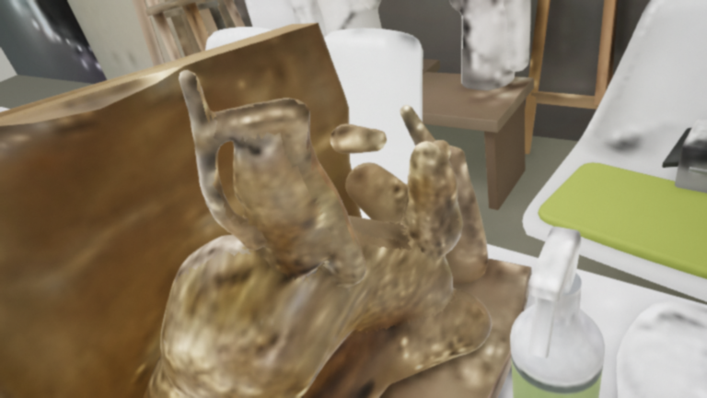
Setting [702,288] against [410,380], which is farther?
[702,288]

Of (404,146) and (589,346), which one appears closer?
(589,346)

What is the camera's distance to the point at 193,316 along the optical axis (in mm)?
330

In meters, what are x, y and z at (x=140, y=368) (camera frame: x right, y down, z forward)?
(-0.154, 0.122, 0.358)

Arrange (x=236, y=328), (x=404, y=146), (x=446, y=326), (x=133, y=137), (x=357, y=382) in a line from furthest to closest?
(x=404, y=146) > (x=446, y=326) > (x=357, y=382) > (x=133, y=137) > (x=236, y=328)

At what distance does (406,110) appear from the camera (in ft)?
1.848

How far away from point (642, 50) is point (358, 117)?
2.429 ft

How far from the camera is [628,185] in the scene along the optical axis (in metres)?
1.116

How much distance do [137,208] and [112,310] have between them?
0.229 ft

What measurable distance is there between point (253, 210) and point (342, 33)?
1.221m

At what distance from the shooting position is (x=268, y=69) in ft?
1.475

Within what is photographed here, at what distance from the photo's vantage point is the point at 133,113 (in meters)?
0.342

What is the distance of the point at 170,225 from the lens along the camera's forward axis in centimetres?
37.2

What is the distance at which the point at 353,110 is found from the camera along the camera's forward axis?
57.93 inches

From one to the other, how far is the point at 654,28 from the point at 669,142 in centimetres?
27.2

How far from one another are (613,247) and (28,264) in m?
1.006

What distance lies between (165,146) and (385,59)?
106.9 centimetres

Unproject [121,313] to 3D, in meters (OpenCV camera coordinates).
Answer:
(-0.159, 0.078, 0.340)

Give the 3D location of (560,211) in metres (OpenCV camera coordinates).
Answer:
(0.454, 0.027, 1.091)

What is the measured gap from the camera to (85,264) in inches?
12.41

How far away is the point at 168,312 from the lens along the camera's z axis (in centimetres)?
34.6

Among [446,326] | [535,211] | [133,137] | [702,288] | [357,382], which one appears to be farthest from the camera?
[535,211]
